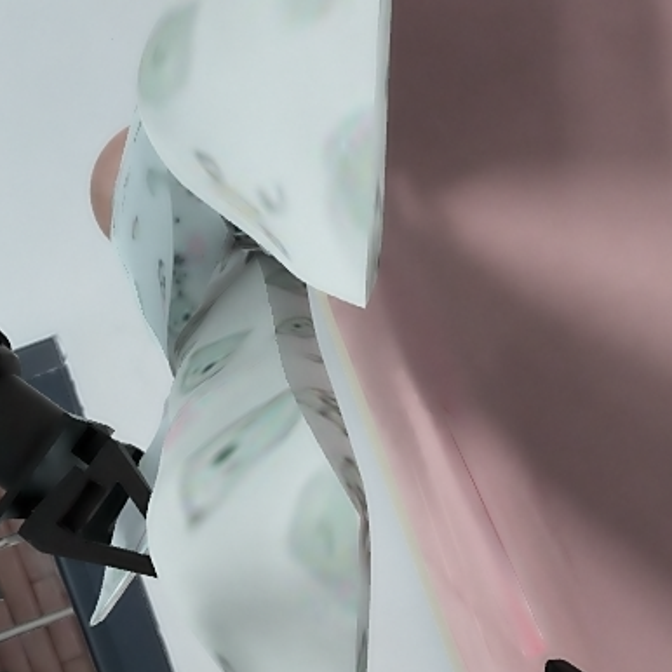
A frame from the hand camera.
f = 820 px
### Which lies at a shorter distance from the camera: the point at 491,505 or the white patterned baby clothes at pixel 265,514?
The white patterned baby clothes at pixel 265,514, I think.

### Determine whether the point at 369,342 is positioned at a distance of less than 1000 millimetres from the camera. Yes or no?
Yes

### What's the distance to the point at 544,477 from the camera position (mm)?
Estimated at 294 millimetres.

